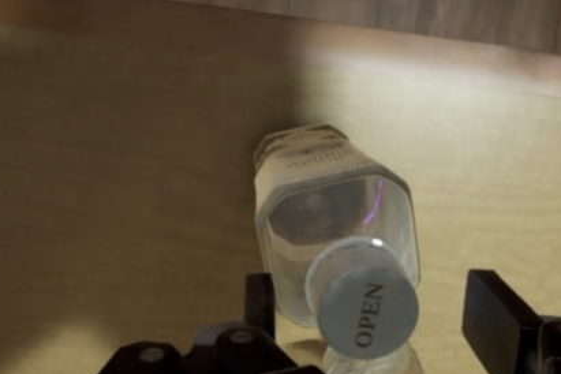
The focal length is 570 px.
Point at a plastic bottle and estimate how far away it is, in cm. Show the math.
Pixel: (296, 201)
Edges: (258, 238), (413, 205)
Apparent span = sqrt((413 - 258)^2 + (238 - 205)^2) = 158 px
Actual span ≈ 5.8 cm
Depth = focal length * actual span / apparent span = 570 * 5.8 / 158 = 20.9 cm
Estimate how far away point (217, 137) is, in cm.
35.8
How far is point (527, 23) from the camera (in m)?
1.066
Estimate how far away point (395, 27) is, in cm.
105.6
